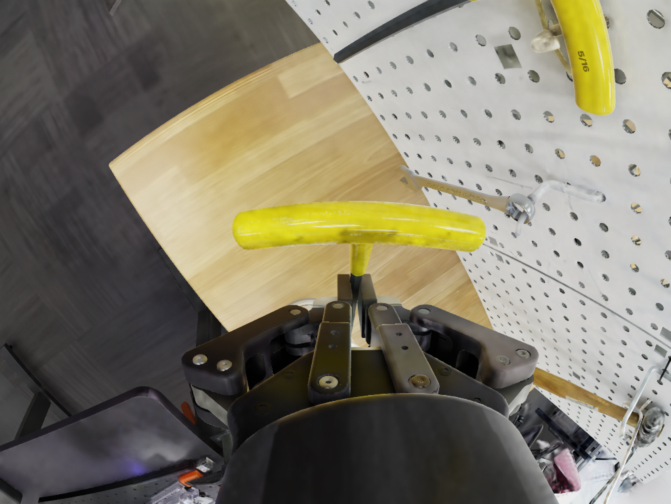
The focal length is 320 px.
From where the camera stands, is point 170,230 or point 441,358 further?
point 170,230

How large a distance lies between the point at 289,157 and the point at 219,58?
797 millimetres

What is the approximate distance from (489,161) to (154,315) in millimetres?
1198

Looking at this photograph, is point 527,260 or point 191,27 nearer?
point 527,260

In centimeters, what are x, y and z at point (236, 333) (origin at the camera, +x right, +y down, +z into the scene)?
(-3.8, 3.1, 11.6)

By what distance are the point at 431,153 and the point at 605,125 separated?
0.192 meters

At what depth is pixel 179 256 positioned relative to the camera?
1.037ft

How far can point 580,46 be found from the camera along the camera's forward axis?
0.252 feet

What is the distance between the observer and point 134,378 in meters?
1.116

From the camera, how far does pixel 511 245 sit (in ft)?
0.928

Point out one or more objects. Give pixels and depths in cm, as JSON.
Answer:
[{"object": "hammer", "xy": [584, 396], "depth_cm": 25.5}, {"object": "spanner", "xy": [525, 203], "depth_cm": 16.7}]

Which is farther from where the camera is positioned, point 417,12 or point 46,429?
point 46,429

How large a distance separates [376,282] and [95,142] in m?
0.994

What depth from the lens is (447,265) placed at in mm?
440

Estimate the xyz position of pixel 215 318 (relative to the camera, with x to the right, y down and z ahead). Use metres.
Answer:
(-0.413, 0.228, 1.036)

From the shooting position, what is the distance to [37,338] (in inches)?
35.60

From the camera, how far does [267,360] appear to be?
0.120 m

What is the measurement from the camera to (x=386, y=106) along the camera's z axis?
0.293m
